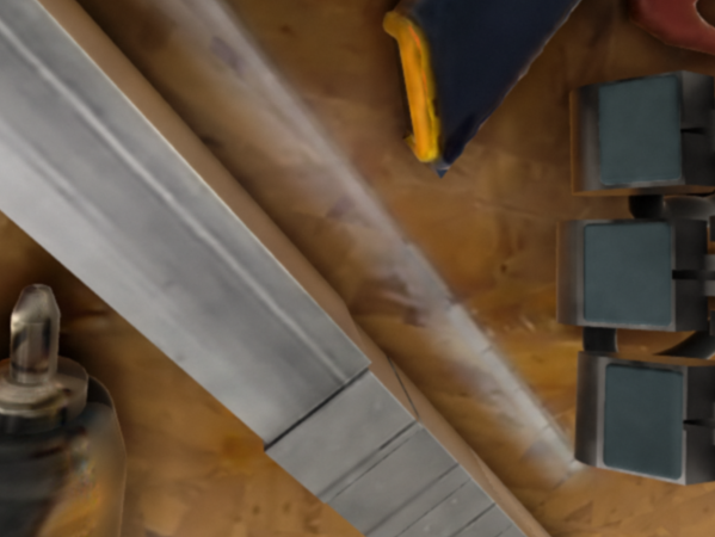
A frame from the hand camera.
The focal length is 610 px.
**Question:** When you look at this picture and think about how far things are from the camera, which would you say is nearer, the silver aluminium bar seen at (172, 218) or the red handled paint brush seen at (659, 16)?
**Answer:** Closer: the silver aluminium bar

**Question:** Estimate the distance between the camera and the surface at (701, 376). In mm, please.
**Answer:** Close to 129 millimeters.

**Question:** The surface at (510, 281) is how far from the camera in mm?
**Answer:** Somewhere near 184 millimeters.

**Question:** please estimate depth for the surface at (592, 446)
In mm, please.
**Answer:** I'd estimate 137 millimeters.

